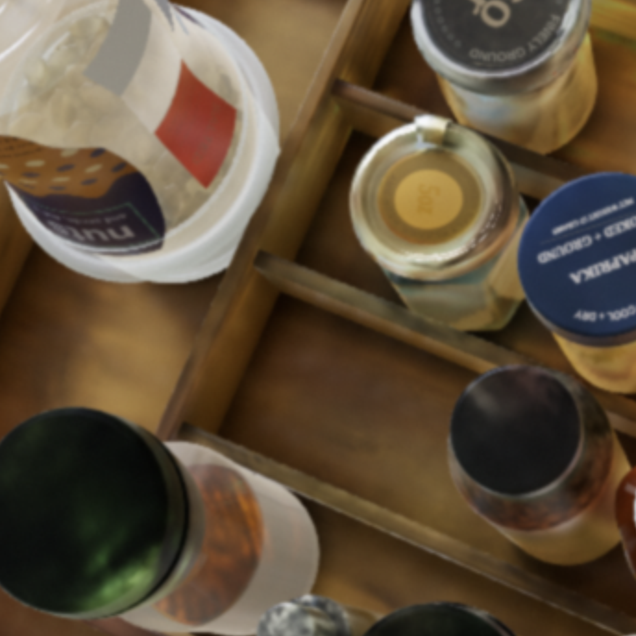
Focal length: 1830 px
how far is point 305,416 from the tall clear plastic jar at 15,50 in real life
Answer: Roughly 213 millimeters in a straight line.
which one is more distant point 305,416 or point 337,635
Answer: Point 305,416 is further.
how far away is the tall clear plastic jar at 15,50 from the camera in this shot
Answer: 460 millimeters from the camera.
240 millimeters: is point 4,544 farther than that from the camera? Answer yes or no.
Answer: yes
